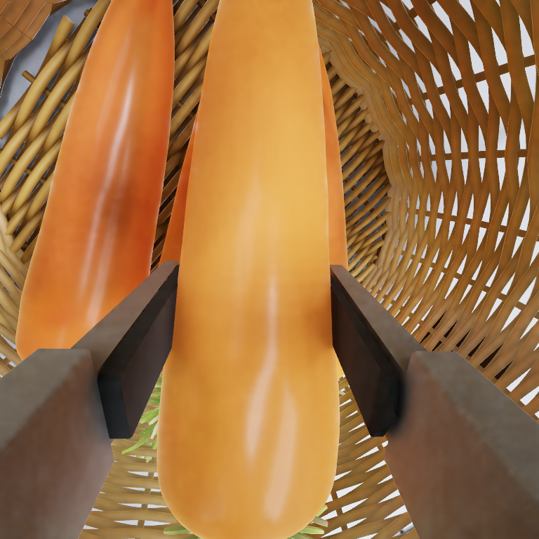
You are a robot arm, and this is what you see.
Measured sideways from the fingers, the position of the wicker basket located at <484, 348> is 0.10 m to the right.
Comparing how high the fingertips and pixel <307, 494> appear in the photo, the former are higher.
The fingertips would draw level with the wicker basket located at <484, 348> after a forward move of 0.02 m.
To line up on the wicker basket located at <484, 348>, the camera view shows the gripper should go down.
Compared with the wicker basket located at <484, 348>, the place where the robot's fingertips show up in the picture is higher.
